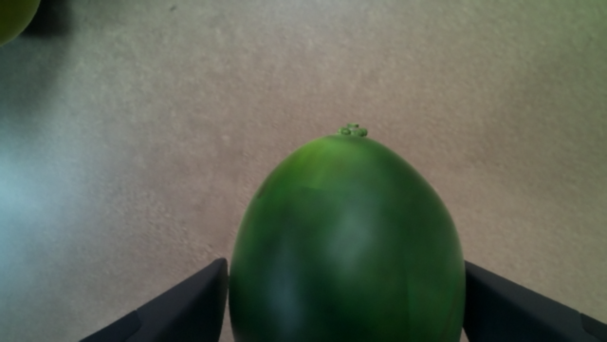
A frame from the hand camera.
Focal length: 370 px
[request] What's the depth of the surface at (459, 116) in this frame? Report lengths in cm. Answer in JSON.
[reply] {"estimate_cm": 17.8}
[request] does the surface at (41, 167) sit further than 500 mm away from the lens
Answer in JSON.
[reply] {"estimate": false}
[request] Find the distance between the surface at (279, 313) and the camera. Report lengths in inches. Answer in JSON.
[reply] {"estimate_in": 2.9}
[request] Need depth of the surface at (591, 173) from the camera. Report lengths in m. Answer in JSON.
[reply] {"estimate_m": 0.183}
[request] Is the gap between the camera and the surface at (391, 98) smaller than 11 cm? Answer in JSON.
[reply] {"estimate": false}
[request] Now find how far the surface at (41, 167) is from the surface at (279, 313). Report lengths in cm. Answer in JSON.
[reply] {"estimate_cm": 17.9}
